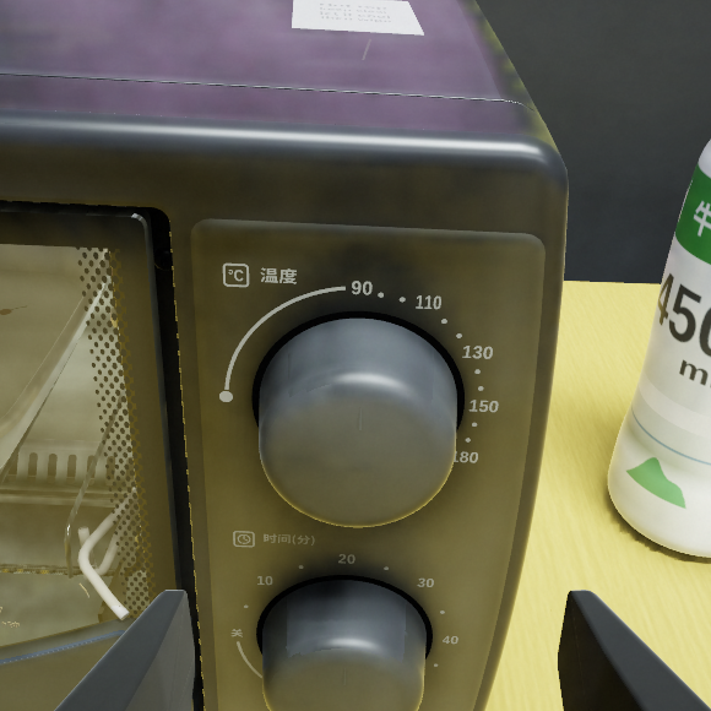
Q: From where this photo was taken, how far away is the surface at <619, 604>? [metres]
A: 0.320m
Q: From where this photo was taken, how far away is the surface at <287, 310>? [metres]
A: 0.155m
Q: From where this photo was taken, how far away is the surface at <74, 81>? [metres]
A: 0.154m
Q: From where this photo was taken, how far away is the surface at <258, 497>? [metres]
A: 0.178m
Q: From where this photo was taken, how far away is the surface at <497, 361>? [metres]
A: 0.160m
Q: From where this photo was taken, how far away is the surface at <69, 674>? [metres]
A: 0.208m
